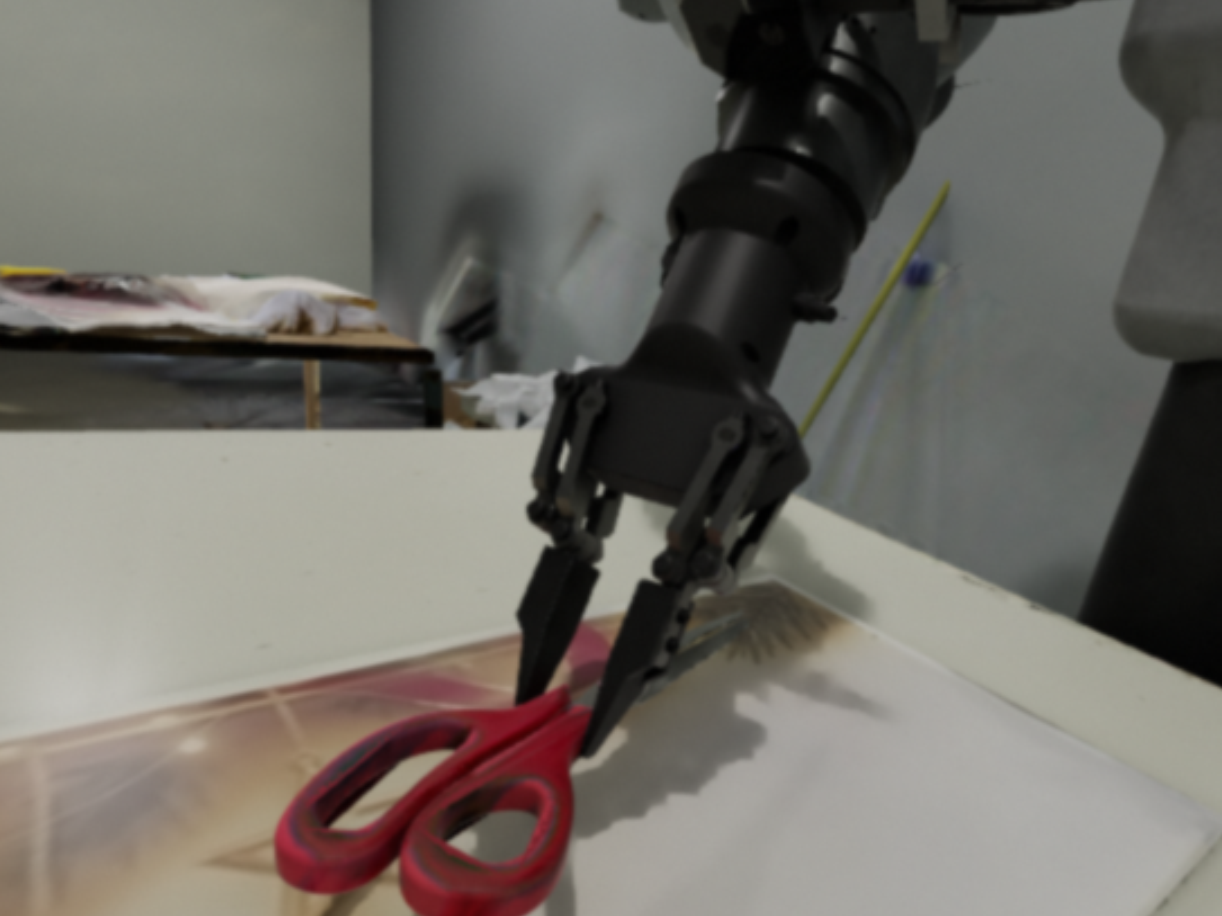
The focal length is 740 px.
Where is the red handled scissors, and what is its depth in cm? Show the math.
Pixel: (491, 759)
Endpoints: (326, 764), (573, 811)
Size in pixels = sqrt((573 - 326)^2 + (811 - 764)^2) = 251 px
Physical size ≈ 6.9 cm
Distance from the camera = focal length * physical size / size in pixels = 740 * 6.9 / 251 = 20.3 cm
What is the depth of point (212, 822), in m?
0.243
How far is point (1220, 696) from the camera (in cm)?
45.1
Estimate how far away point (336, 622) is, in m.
0.389
